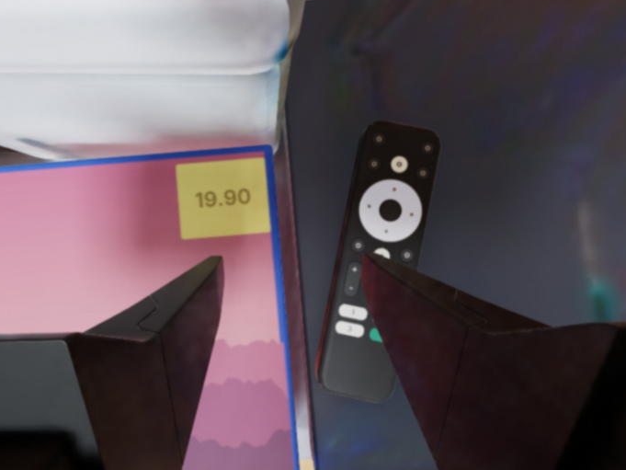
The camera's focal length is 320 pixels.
Query: How should the jaws travel relative to themselves to get to the surface at <424, 43>?
Options: 73 mm left; 81 mm down; 90 mm forward | 73 mm right; 81 mm up; 90 mm forward | 73 mm right; 81 mm down; 90 mm forward | 73 mm left; 81 mm up; 90 mm forward
Result: 73 mm right; 81 mm up; 90 mm forward
Query: If the end effector should aim straight at the surface at <325, 180>, what in-plane move is needed?
Options: 22 mm right; 15 mm up | 22 mm left; 15 mm up
Result: 22 mm right; 15 mm up
Query: How far laterally do the gripper fingers have to travel to be aligned with the surface at <311, 284>, in mm?
Result: 14 mm right
Query: How far forward until the jaws are level with the surface at <325, 180>?
Options: 65 mm | 24 mm | 39 mm | 14 mm
Result: 65 mm
Query: tcp to the surface at <311, 284> along the approach axis, how far
Options: 10 mm | 5 mm | 21 mm | 45 mm
Result: 45 mm
